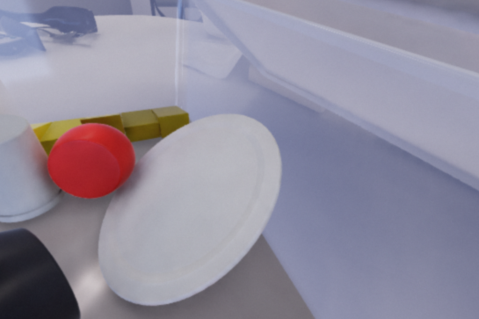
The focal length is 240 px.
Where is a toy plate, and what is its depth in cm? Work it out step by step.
Position in the image: (182, 225)
Edges: (124, 298), (257, 120)
Size in the image = √((257 - 124)² + (298 - 120)²) = 222 px
True size ≈ 10.8 cm
Distance from the camera = focal length × true size / size in the image = 240 × 10.8 / 222 = 11.7 cm
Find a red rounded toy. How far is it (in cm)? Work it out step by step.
Position in the image: (83, 153)
Edges: (74, 195), (109, 125)
Size in the image = √((109 - 74)² + (195 - 125)²) = 78 px
True size ≈ 4.7 cm
Distance from the camera = focal length × true size / size in the image = 240 × 4.7 / 78 = 14.5 cm
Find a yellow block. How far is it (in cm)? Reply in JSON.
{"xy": [138, 130], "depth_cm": 20.7}
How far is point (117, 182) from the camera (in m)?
0.15
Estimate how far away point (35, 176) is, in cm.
13.7
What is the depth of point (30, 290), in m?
0.07
